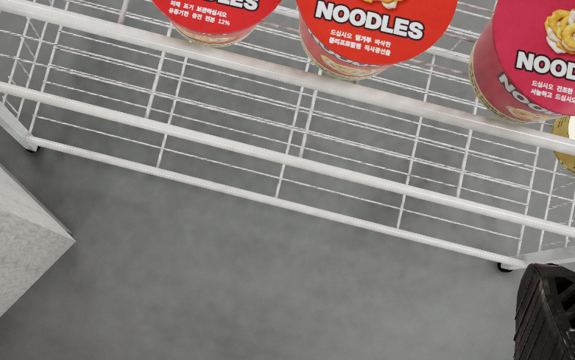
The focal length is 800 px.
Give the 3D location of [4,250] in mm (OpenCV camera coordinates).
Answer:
(-260, 65, 725)

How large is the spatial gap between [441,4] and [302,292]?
69.0 cm

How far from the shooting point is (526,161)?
1159 millimetres

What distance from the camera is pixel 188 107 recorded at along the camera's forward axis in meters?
1.114

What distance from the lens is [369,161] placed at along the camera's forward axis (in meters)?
1.133

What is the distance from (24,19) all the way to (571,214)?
764 mm

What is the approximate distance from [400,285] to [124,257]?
1.245ft

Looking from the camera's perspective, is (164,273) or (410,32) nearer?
(410,32)

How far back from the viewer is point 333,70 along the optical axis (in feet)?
1.673

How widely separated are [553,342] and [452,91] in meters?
1.073

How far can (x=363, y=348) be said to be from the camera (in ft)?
3.593

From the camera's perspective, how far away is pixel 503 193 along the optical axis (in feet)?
3.767

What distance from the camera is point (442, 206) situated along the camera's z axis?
1136mm

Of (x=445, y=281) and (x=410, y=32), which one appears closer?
(x=410, y=32)

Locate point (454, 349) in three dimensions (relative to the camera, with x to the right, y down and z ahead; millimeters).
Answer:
(229, 232, 1109)

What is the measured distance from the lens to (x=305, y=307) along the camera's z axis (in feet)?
3.589

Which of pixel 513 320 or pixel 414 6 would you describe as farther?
pixel 513 320

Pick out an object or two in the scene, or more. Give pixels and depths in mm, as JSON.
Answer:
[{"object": "white wire rack", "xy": [183, 48], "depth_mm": 512}, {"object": "noodle cup", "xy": [542, 69], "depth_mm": 458}]
